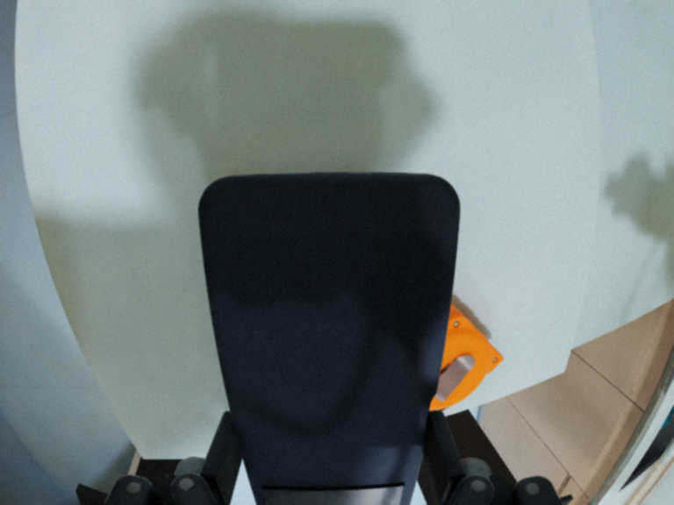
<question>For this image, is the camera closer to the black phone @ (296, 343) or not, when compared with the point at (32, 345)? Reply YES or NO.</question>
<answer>YES.</answer>
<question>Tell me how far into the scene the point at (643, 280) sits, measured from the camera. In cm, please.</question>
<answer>~29.7 cm.</answer>
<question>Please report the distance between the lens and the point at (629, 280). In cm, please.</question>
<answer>~29.0 cm.</answer>
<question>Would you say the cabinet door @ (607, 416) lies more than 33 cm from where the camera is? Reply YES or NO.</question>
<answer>YES.</answer>
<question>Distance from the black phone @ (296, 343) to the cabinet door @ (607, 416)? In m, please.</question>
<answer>~1.008 m.</answer>
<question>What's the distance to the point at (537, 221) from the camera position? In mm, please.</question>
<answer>~213 mm.</answer>
